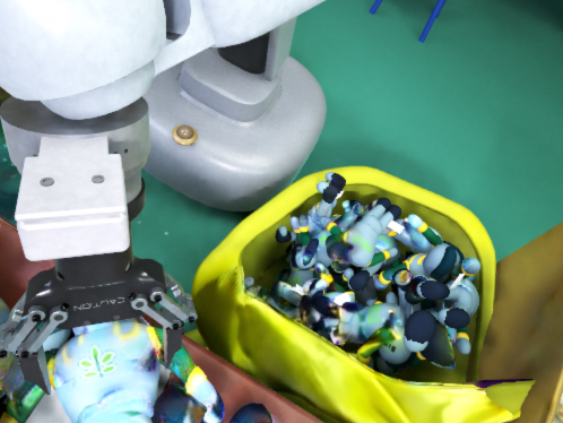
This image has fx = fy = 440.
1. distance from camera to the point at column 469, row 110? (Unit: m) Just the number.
1.934
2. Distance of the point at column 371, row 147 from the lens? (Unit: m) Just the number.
1.645
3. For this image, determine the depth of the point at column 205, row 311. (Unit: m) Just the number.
0.821
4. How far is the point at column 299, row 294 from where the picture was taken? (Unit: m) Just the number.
1.043
